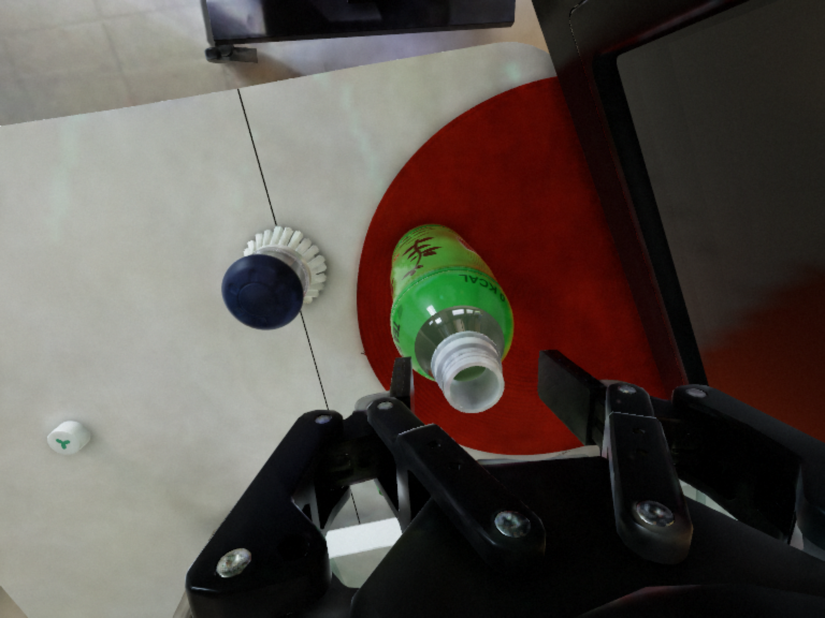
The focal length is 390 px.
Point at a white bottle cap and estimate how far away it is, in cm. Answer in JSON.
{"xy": [69, 432], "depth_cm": 38.9}
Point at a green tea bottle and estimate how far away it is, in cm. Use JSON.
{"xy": [437, 333], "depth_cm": 18.5}
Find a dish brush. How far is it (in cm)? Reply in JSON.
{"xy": [287, 282], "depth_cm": 28.0}
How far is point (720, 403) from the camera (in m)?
0.110
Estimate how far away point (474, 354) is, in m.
0.162
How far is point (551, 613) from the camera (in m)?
0.061
